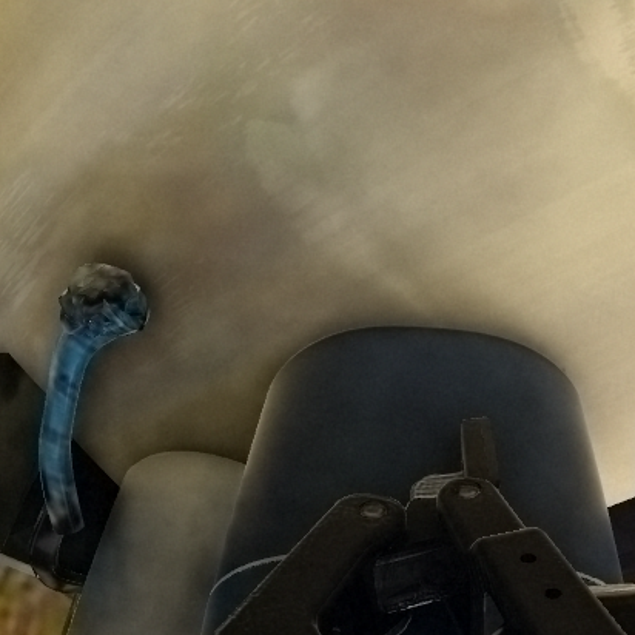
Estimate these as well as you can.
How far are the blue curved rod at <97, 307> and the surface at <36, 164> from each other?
About 5.6 cm.
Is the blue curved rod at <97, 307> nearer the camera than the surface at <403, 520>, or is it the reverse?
The surface at <403, 520>.
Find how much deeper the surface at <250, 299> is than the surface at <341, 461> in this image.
About 5.4 cm.
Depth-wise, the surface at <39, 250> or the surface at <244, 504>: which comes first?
The surface at <244, 504>.
